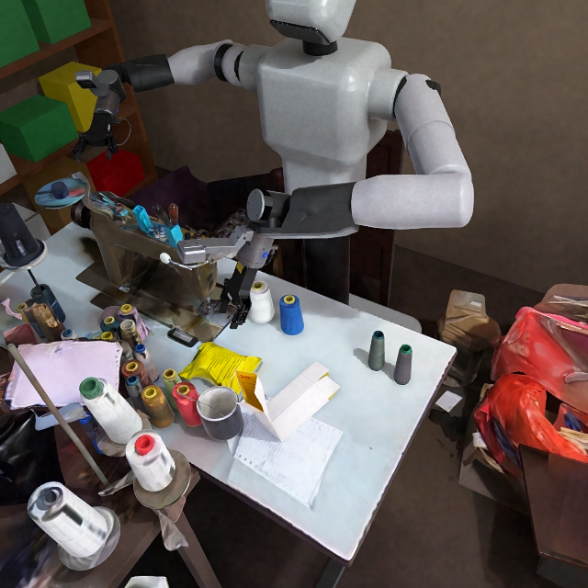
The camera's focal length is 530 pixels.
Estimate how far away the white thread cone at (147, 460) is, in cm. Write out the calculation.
Real size ≈ 6.3 cm
Opposite edges: (132, 469), (167, 451)
Apparent size = √((167 - 132)² + (469 - 451)²) = 39 px
Depth = focal length × real size / apparent size = 530 × 6.3 / 39 = 85.6 cm
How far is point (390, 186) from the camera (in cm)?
87.1
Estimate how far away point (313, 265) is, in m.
1.485
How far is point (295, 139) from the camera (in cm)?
118.2
